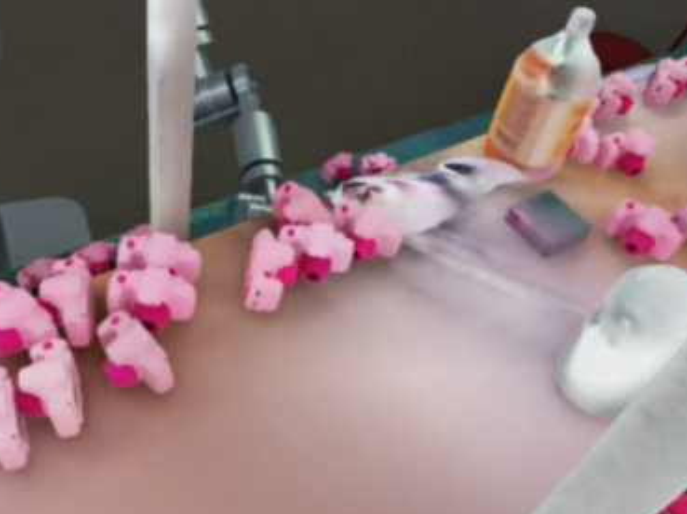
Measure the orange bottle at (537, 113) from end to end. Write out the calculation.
Physical span ≈ 15.0 cm
Opposite edges: (512, 165), (570, 48)
Apparent span = √((570 - 512)² + (165 - 48)²) = 131 px
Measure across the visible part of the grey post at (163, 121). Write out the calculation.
Physical span ≈ 4.0 cm
Opposite edges: (148, 121), (193, 121)
Apparent span = 193 - 148 = 45 px
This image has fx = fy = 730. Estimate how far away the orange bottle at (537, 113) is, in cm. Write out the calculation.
Depth = focal length · physical span / apparent span = 730 · 15.0 / 131 = 83.6 cm
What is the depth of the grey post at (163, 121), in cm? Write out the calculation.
Depth = focal length · physical span / apparent span = 730 · 4.0 / 45 = 64.9 cm
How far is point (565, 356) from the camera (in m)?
0.709
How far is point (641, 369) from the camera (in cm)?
63.6
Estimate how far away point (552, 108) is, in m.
0.847
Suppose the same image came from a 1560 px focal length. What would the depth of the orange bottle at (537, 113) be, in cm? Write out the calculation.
Depth = focal length · physical span / apparent span = 1560 · 15.0 / 131 = 178.6 cm
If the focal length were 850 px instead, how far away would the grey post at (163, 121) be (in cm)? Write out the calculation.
Depth = focal length · physical span / apparent span = 850 · 4.0 / 45 = 75.6 cm
